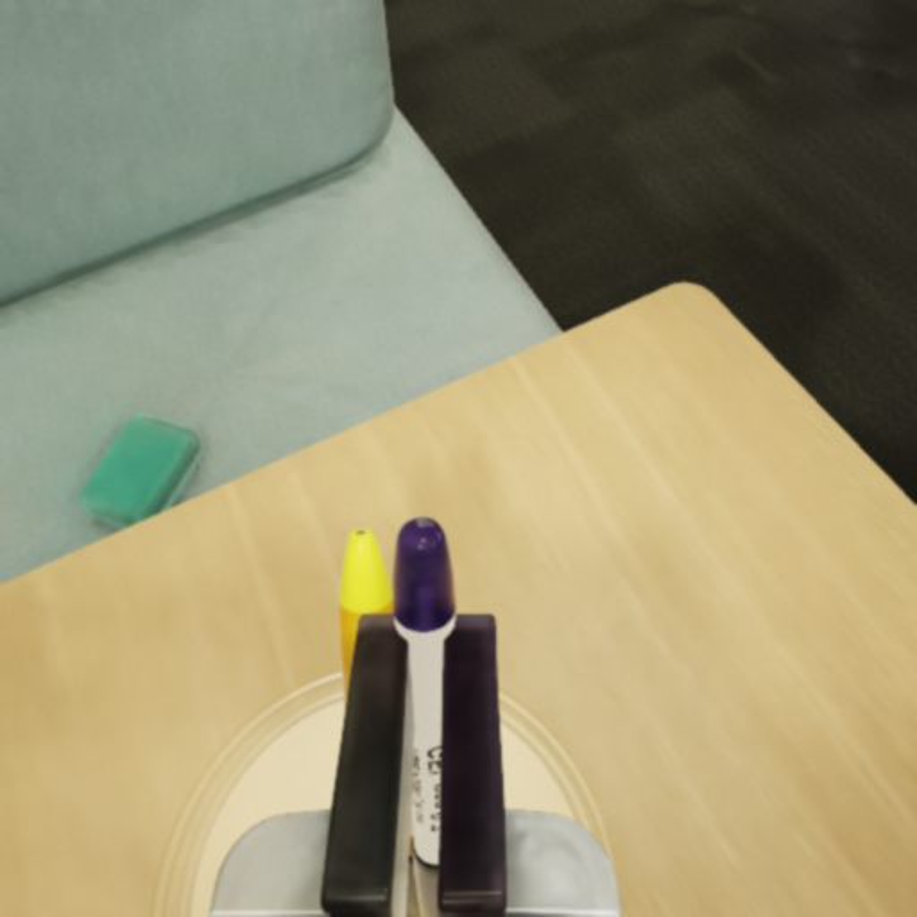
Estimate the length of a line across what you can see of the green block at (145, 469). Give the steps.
Actual size ≈ 9.5 cm
Edges: (109, 524), (176, 424)
Size in pixels = sqrt((176 - 109)^2 + (524 - 424)^2) = 120 px
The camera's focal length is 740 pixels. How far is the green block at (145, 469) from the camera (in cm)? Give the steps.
Distance from the camera = focal length * actual size / size in pixels = 740 * 9.5 / 120 = 58.6 cm
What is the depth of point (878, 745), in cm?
23.6
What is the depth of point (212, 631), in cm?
25.7
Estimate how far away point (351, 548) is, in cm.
14.4
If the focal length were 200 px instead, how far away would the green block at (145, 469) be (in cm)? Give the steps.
Distance from the camera = focal length * actual size / size in pixels = 200 * 9.5 / 120 = 15.8 cm
